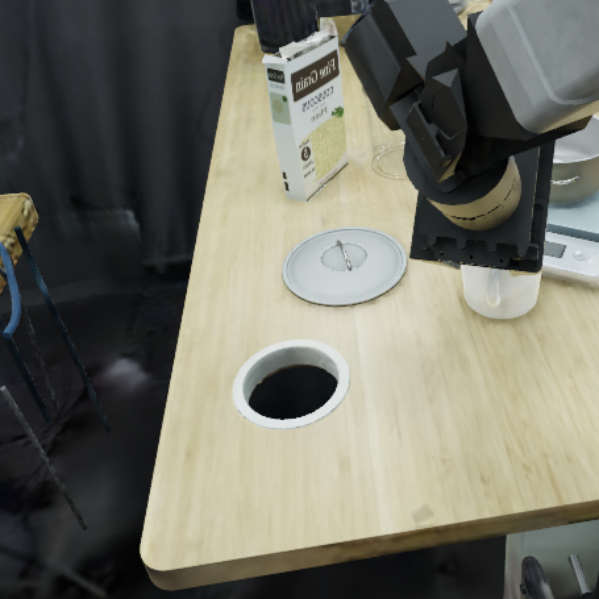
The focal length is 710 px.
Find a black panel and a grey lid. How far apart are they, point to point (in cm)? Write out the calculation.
Black panel: pixel (278, 25), depth ≈ 113.8 cm
Grey lid: pixel (352, 261), depth ≈ 68.3 cm
Offset across the image ≈ 37.0 cm
Depth offset = 113.8 − 68.3 = 45.5 cm
Straight-line distance = √(offset across the image² + depth offset²) = √(37.0² + 45.5²) = 58.6 cm
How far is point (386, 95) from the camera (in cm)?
38.8
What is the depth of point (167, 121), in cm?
167.9
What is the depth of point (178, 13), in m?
1.561
